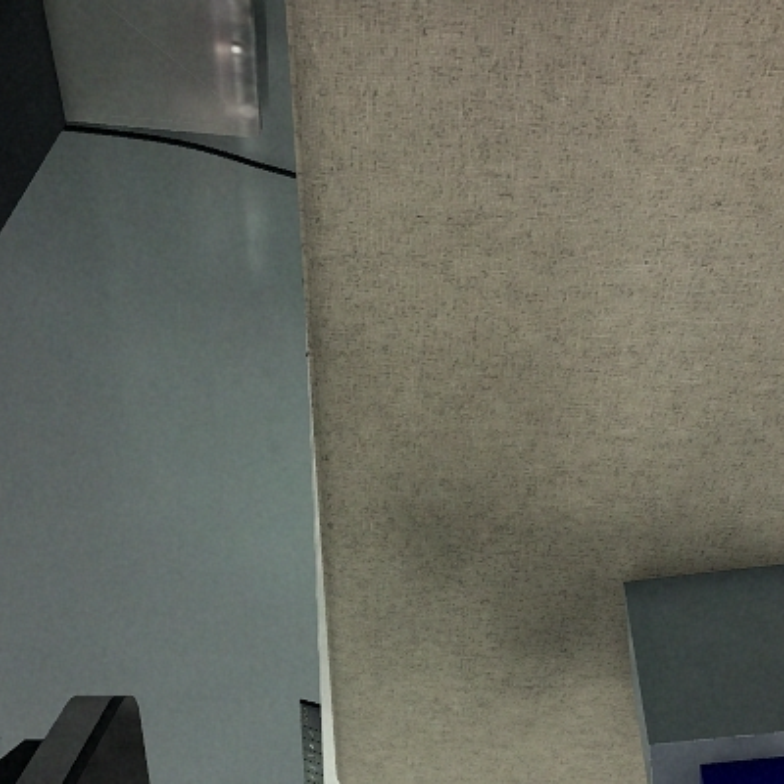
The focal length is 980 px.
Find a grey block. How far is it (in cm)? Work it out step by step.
Pixel: (730, 686)
Edge pixels: (738, 568), (759, 758)
Size in the image = √((759 − 738)² + (758 − 568)²) = 191 px
Real size ≈ 8.0 cm
Depth = focal length × real size ÷ size in the image = 980 × 8.0 ÷ 191 = 41.0 cm
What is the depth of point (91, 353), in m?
1.313
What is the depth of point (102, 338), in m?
1.296
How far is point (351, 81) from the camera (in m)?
0.271
